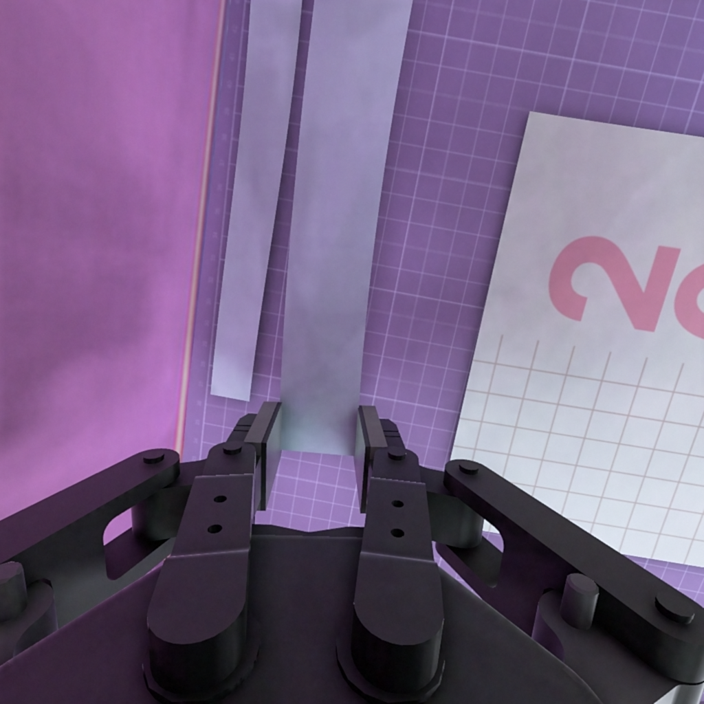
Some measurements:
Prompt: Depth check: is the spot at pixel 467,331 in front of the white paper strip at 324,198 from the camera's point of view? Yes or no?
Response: no

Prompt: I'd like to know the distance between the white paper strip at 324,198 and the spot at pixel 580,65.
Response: The distance is about 0.12 meters.

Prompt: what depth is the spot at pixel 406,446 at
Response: 0.20 meters, roughly.

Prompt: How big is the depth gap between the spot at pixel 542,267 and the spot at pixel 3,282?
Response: Estimated 0.08 meters.

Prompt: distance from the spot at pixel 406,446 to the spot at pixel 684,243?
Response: It's about 0.15 meters.

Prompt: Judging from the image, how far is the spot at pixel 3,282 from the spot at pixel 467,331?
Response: roughly 0.16 meters

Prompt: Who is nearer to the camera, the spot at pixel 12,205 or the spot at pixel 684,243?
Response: The spot at pixel 12,205 is nearer.

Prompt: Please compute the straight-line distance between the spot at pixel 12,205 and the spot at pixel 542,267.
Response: Somewhere around 0.18 meters.

